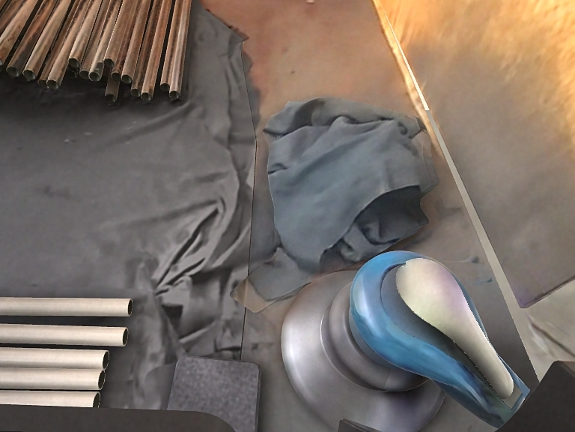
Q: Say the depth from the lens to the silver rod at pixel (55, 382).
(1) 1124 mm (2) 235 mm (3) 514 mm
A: (2)
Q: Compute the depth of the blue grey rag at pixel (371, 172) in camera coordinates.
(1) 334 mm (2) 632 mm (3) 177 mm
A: (1)
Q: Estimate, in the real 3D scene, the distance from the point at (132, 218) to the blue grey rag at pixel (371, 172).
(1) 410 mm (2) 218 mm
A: (2)
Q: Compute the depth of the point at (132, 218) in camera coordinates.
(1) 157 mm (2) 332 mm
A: (2)
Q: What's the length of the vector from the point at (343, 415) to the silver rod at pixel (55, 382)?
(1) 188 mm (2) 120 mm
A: (1)
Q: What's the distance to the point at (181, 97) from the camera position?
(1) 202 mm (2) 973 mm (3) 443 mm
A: (3)
